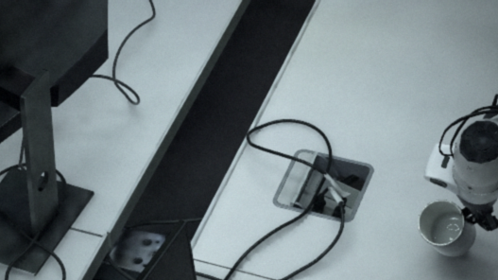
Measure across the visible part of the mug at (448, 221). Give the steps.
Real span ≈ 8.8 cm
Edges: (438, 251), (455, 204)
Span in the image = √((455 - 438)² + (251 - 204)²) = 50 px
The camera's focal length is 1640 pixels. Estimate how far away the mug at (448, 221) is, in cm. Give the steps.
Depth = focal length · real span / span in the image = 1640 · 8.8 / 50 = 288.6 cm
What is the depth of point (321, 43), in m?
3.387
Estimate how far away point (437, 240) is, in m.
2.926
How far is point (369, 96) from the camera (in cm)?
326.6
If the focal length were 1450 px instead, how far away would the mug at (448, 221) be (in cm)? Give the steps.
Depth = focal length · real span / span in the image = 1450 · 8.8 / 50 = 255.2 cm
